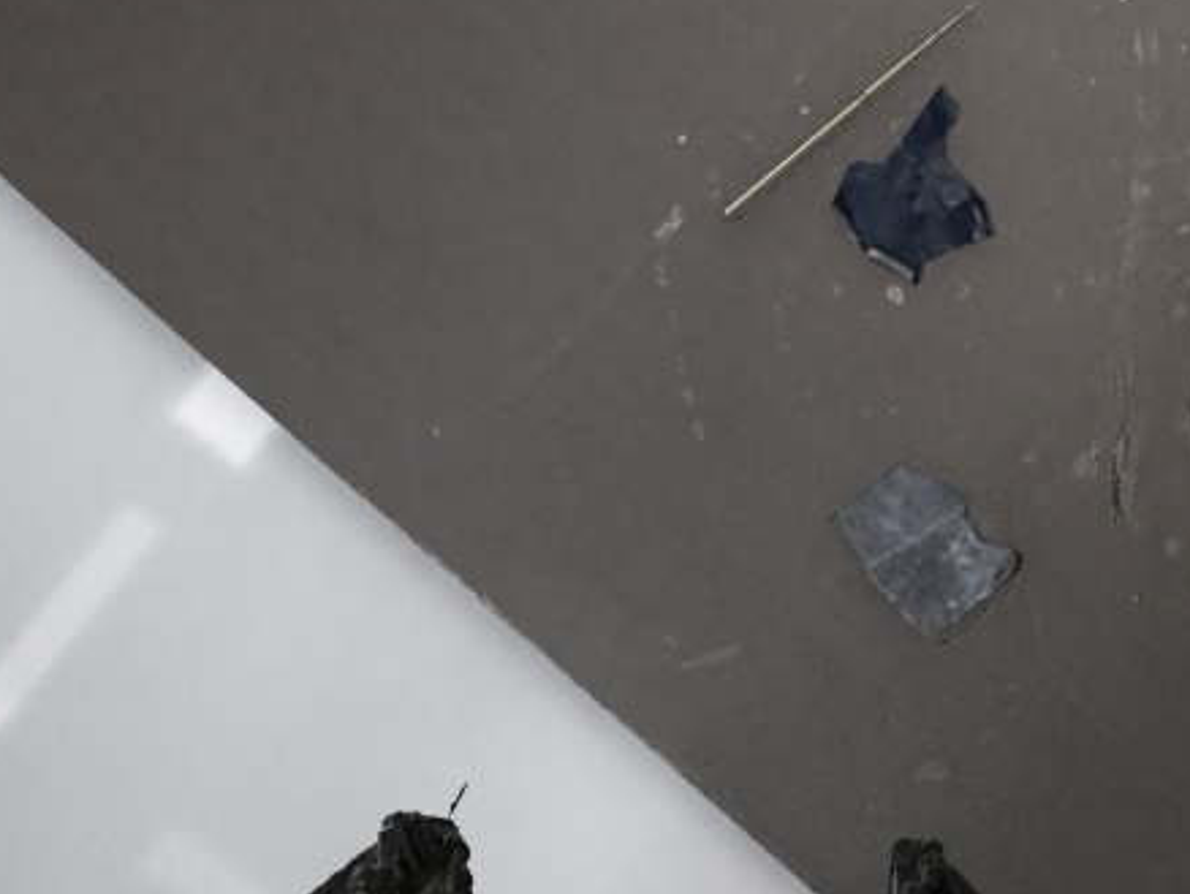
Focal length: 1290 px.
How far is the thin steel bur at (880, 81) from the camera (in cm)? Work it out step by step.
True size ≈ 4.6 cm
Endpoints: (725, 214), (977, 0)
Apparent size = sqrt((977 - 725)^2 + (214 - 0)^2) = 331 px
Distance from the camera = focal length * true size / apparent size = 1290 * 4.6 / 331 = 17.9 cm
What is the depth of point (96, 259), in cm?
17.8
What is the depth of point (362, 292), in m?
0.18
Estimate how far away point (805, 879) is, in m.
0.20
